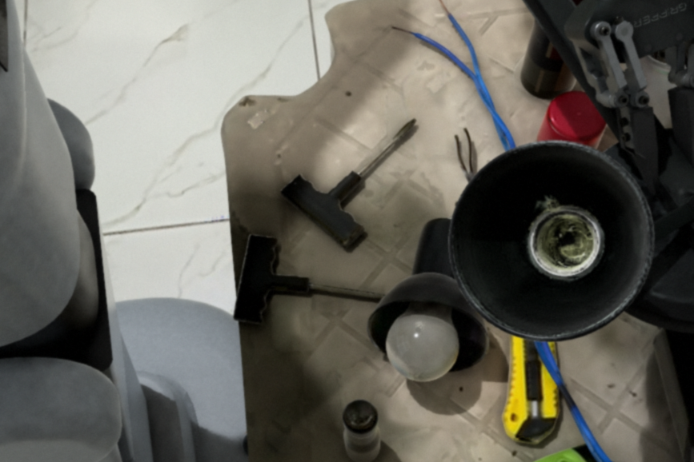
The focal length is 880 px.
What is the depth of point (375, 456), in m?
0.723
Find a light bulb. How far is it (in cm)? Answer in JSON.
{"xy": [414, 333], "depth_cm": 68.6}
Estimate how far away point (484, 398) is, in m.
0.742
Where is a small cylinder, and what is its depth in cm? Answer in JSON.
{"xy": [367, 437], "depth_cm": 65.3}
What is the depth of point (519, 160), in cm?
45.2
